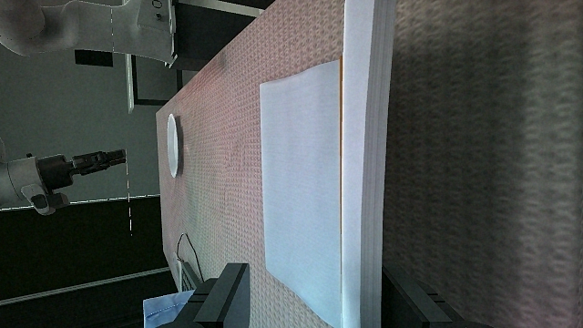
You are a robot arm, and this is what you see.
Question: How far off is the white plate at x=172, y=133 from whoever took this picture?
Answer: 0.901 m

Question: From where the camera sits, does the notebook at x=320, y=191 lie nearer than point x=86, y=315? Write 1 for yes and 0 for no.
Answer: 1

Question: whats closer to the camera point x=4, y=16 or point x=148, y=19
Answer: point x=4, y=16

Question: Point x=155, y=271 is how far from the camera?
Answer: 1.638 m

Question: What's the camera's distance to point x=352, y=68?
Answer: 0.104 m

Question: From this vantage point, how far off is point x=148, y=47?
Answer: 0.808 m

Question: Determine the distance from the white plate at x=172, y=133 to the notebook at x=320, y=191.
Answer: 0.752 m

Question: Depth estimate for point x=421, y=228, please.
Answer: 0.176 m

